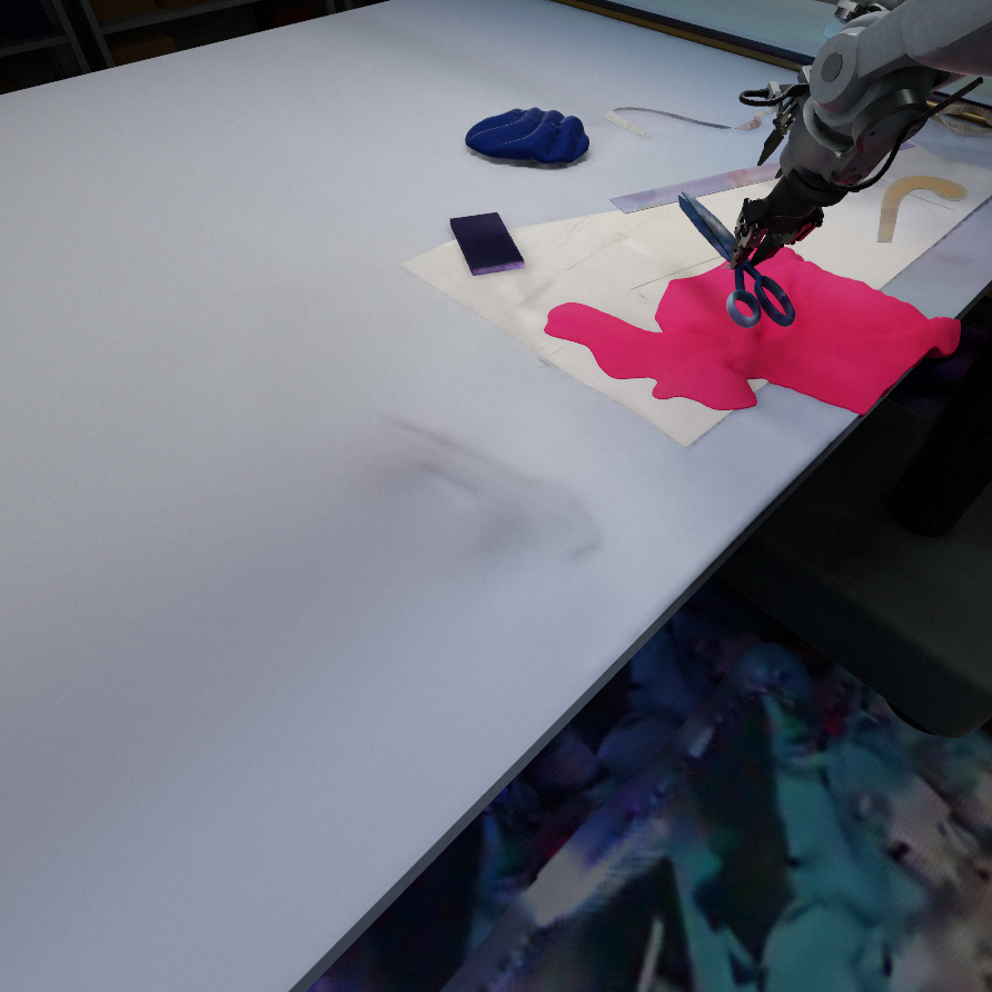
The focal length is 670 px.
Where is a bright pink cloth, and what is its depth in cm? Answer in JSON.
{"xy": [717, 359], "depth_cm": 85.4}
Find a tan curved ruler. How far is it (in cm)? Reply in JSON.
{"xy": [921, 182], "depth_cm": 120.0}
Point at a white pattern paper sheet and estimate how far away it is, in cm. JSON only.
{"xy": [632, 266], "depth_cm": 101.7}
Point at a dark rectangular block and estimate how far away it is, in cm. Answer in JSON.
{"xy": [483, 238], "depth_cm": 104.7}
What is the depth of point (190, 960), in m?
0.451
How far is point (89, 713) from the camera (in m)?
0.562
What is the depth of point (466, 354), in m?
0.879
